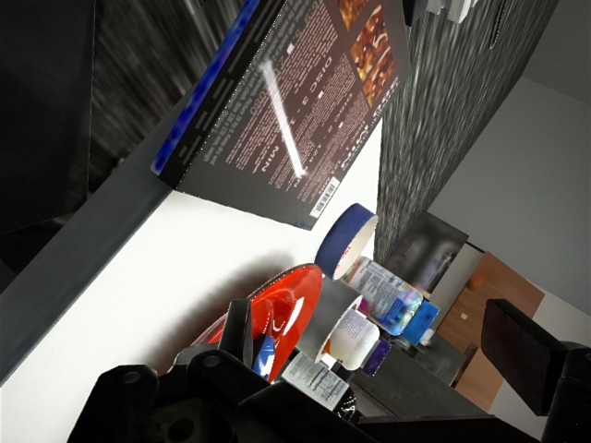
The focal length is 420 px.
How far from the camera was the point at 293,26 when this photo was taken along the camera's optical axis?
15.7 centimetres

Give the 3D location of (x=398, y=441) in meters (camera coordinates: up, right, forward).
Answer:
(-0.044, 0.021, 0.084)

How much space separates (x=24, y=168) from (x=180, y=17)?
520 mm

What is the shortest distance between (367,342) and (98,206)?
37.5 cm

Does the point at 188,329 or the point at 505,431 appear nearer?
the point at 505,431

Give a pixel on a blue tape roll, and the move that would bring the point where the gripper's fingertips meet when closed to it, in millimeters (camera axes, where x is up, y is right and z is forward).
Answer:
(360,221), offset (33, 39, 250)

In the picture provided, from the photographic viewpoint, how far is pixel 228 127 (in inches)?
6.21

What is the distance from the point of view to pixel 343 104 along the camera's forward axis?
235 millimetres

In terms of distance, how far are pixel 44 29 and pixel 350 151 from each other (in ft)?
2.282

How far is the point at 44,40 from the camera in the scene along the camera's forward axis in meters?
0.729

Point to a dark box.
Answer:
[274,90]

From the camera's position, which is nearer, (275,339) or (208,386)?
(208,386)

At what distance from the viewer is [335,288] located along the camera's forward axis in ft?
1.636

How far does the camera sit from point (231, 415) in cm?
8.9

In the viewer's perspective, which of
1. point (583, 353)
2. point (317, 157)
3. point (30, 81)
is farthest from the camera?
point (30, 81)

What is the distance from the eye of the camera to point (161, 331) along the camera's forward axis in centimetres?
24.1

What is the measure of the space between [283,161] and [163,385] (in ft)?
0.433

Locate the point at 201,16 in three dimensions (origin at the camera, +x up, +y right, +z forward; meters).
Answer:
(0.536, -0.245, 1.093)

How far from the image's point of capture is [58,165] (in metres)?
0.900
